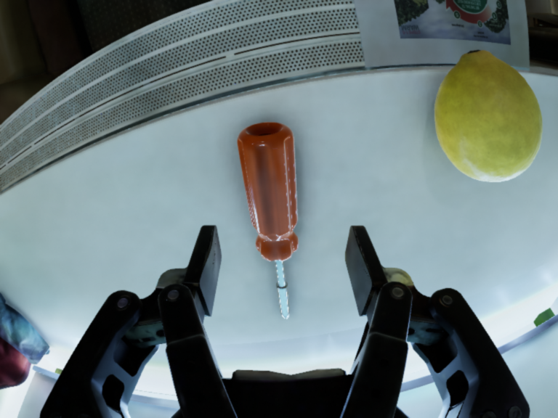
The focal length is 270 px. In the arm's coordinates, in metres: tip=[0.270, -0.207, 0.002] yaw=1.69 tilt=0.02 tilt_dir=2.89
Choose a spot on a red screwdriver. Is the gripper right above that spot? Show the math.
Red screwdriver: at (271, 160)
Going straight down, the gripper lands at: (282, 212)
Offset right in the image ≈ -0.006 m
Offset up in the image ≈ 0.032 m
Image right, in the arm's axes = (cos(yaw), sin(yaw)) = (cos(1.69), sin(1.69)) = (-0.119, 0.993)
Image up, in the arm's axes = (-sin(yaw), cos(yaw)) = (-0.993, -0.119)
Move = offset right × image right + offset up × image up = -0.006 × (-0.119, 0.993) + 0.032 × (-0.993, -0.119) = (-0.031, -0.010) m
Goal = tip + move = (0.270, -0.207) + (-0.031, -0.010) = (0.239, -0.217) m
Distance to move = √((-0.031)² + (-0.010)²) = 0.033 m
Lined up (within 0.02 m)? 0.033 ≥ 0.02, so no
